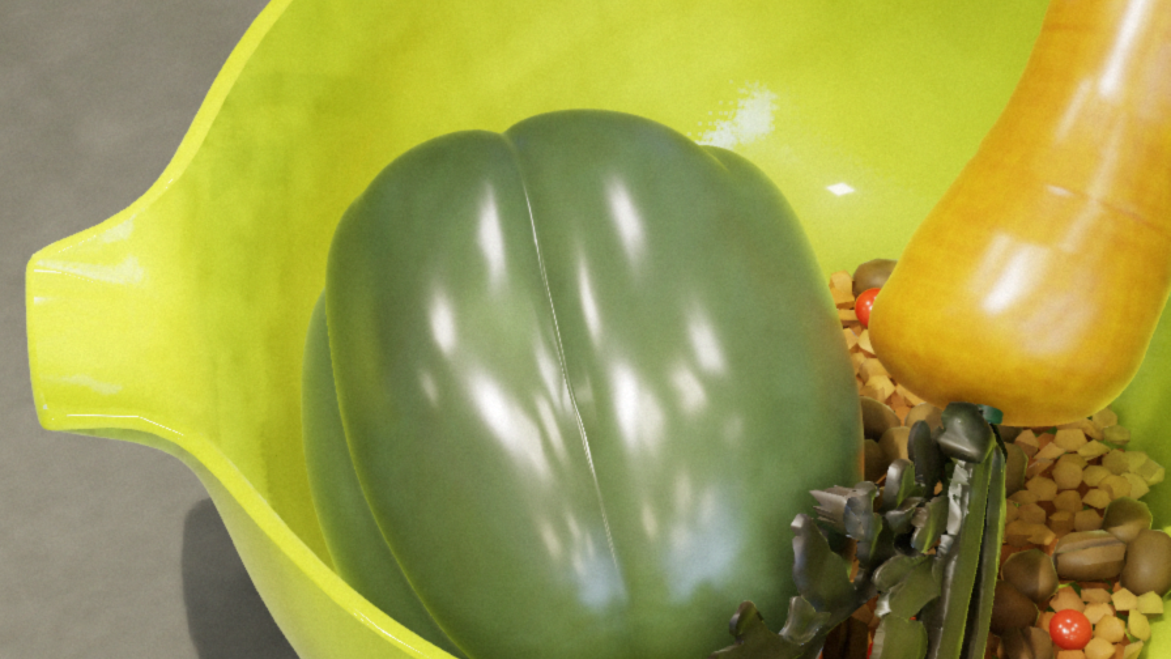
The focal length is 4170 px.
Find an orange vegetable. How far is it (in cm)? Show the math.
Pixel: (1023, 337)
Endpoints: (921, 221), (1153, 333)
Apparent size = √((1153 − 921)² + (333 − 221)²) = 258 px
Physical size ≈ 3.7 cm
Distance = focal length × physical size ÷ apparent size = 4170 × 3.7 ÷ 258 = 59.8 cm
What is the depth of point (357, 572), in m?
0.61
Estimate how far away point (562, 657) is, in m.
0.58
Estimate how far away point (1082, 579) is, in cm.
63.7
